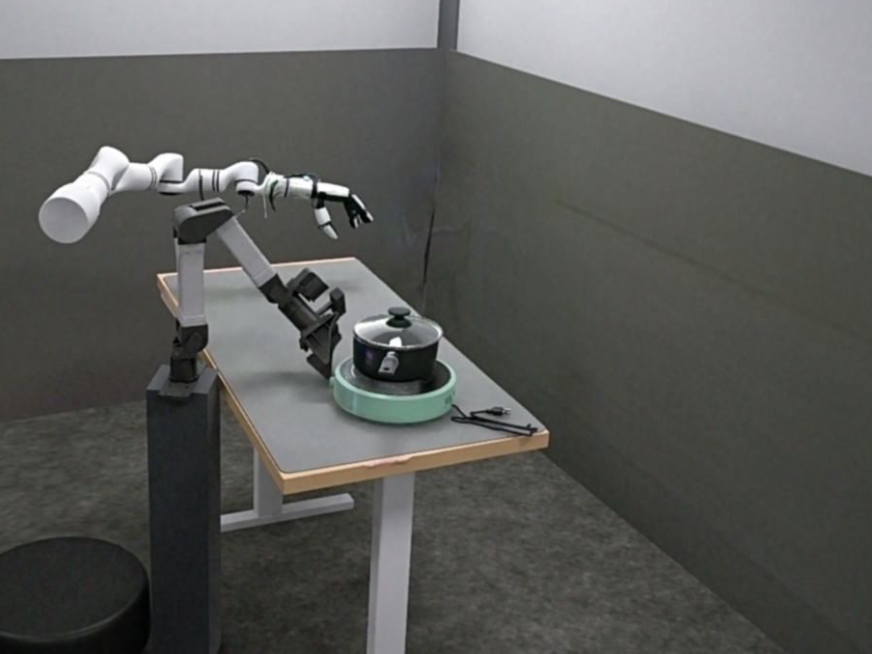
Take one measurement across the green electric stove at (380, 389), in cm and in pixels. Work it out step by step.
Actual size ≈ 27.4 cm
Opposite edges: (331, 388), (455, 392)
Size in the image = √((455 - 331)² + (392 - 388)²) = 124 px
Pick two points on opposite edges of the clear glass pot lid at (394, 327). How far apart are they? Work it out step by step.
Actual size ≈ 19.4 cm
Opposite edges: (354, 327), (440, 327)
Size in the image = 440 - 354 = 86 px
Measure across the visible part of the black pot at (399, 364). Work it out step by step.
Actual size ≈ 18.4 cm
Opposite edges: (353, 353), (435, 363)
Size in the image = √((435 - 353)² + (363 - 353)²) = 83 px
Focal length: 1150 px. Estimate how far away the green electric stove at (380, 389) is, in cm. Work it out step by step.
Depth = focal length × actual size / size in the image = 1150 × 27.4 / 124 = 254.1 cm
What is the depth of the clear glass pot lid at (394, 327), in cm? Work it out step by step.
Depth = focal length × actual size / size in the image = 1150 × 19.4 / 86 = 259.4 cm
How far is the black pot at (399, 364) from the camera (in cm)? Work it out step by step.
Depth = focal length × actual size / size in the image = 1150 × 18.4 / 83 = 254.9 cm
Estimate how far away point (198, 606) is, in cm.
276.1
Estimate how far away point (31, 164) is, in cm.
384.1
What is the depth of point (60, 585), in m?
2.805
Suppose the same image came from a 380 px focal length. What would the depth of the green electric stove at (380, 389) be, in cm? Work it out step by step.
Depth = focal length × actual size / size in the image = 380 × 27.4 / 124 = 84.0 cm
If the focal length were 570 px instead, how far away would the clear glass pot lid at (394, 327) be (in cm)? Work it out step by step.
Depth = focal length × actual size / size in the image = 570 × 19.4 / 86 = 128.6 cm
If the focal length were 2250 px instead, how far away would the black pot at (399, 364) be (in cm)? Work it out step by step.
Depth = focal length × actual size / size in the image = 2250 × 18.4 / 83 = 498.8 cm
